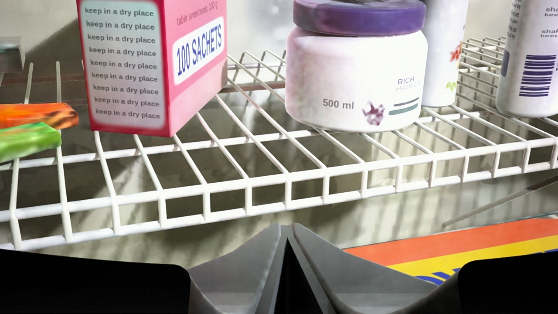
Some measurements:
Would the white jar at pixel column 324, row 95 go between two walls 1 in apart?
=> no
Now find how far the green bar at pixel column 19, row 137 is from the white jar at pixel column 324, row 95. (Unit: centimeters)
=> 20.1 cm
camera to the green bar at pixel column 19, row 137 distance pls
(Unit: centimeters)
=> 35.9 cm
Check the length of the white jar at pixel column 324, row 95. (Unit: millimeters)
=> 101 mm
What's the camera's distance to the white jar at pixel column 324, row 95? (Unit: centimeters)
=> 40.5 cm
